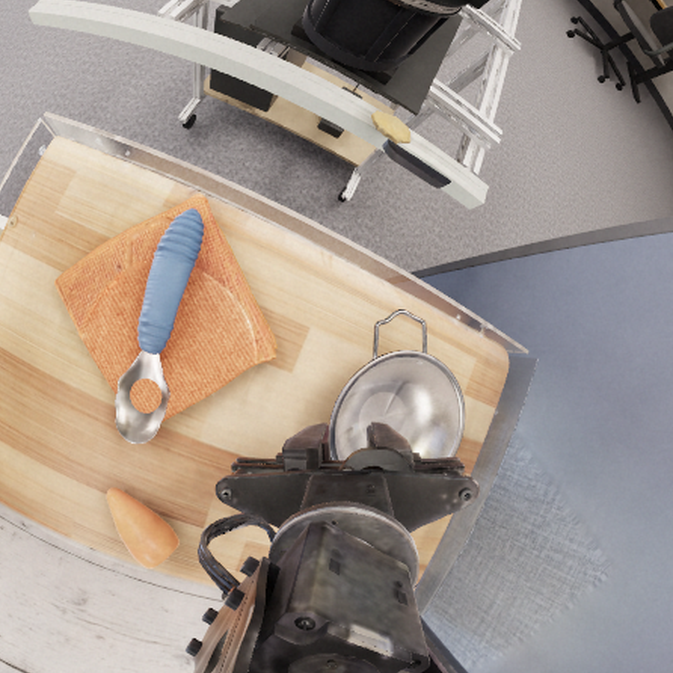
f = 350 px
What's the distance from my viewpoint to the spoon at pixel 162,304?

16.6 cm

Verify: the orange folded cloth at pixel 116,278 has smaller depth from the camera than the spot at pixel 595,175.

Yes

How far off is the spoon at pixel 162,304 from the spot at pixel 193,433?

8.1 cm

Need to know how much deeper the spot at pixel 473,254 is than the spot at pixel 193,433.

79.9 cm

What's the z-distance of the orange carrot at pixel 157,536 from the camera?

16.1 cm

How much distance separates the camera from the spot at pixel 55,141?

15.4 cm

